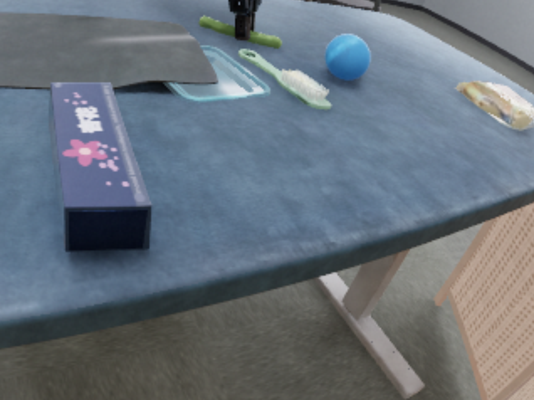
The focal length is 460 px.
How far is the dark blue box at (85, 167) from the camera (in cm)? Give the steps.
Physical size ≈ 5.5 cm
Endpoints: (54, 172), (137, 161)
Size in the image = √((137 - 54)² + (172 - 161)²) = 84 px
Depth = focal length × physical size / size in the image = 460 × 5.5 / 84 = 30.1 cm
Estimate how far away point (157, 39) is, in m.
0.56
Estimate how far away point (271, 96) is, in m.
0.51
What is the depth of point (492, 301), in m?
1.05
